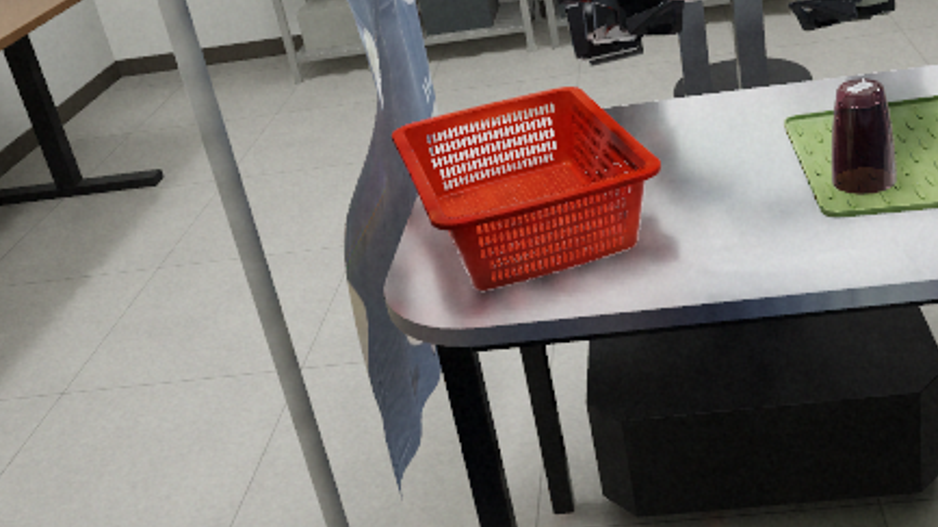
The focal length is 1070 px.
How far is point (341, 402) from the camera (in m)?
2.371
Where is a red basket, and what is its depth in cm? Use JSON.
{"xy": [588, 181], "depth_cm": 143.1}
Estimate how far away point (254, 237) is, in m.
1.053
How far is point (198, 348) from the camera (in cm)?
268.0
